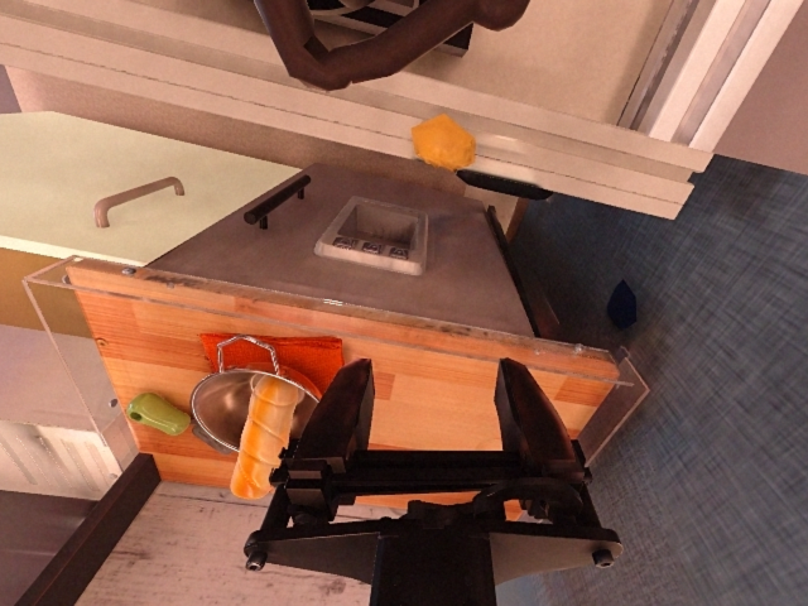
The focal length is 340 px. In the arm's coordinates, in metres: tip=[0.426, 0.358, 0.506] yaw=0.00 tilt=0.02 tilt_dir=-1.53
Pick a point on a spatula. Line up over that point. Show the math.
Spatula: at (149, 415)
Where the gripper would land: (436, 153)
Error right in the picture ≈ -0.222 m
Error up in the picture ≈ -0.109 m
Picture right, in the arm's axes = (cos(yaw), sin(yaw)) = (cos(0.00), sin(0.00)) = (1.000, 0.000)
Picture up, in the arm's axes = (-sin(yaw), cos(yaw)) = (0.000, 1.000)
Move = error right * picture right + error up * picture up = -0.222 * (1.000, 0.000) + (-0.109) * (0.000, 1.000) = (-0.222, -0.109) m
Target = tip + move = (0.426, 0.358) + (-0.222, -0.109) = (0.204, 0.249) m
Length of the move = sqrt((-0.222)^2 + (-0.109)^2) = 0.247 m
Lined up to begin with (within 0.02 m)? 0.247 >= 0.02, so no
